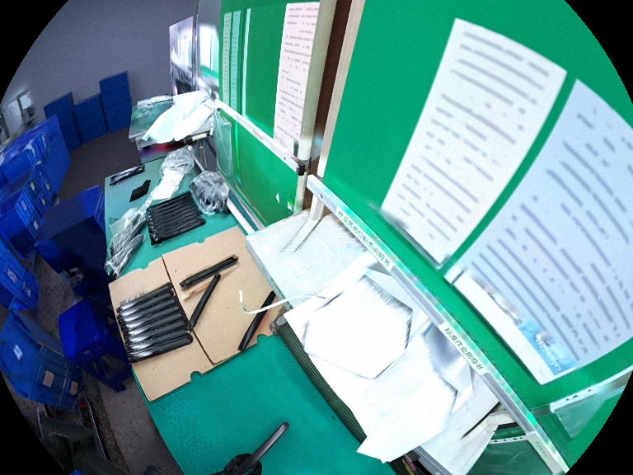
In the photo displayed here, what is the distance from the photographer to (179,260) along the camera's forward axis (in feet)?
2.591

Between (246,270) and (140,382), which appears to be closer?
(140,382)

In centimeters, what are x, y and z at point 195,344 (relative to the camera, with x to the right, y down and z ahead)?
(-37.2, 32.9, 61.3)

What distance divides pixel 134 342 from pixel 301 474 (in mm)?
631

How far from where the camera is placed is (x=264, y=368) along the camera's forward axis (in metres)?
0.616

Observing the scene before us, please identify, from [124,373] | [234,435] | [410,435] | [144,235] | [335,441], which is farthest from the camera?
[124,373]

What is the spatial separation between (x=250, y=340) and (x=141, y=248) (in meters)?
0.598

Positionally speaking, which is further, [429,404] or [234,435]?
[234,435]

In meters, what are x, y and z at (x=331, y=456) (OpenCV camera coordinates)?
(0.043, 0.613, 0.461)

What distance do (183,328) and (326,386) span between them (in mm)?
473

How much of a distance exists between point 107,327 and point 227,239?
92.8 centimetres

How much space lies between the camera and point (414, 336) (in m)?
0.376

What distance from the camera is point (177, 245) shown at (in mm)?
836

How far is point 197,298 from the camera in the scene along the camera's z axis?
28.02 inches

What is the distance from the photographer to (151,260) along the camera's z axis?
0.766 m

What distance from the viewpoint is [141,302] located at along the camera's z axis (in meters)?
0.636

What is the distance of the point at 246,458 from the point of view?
382 millimetres
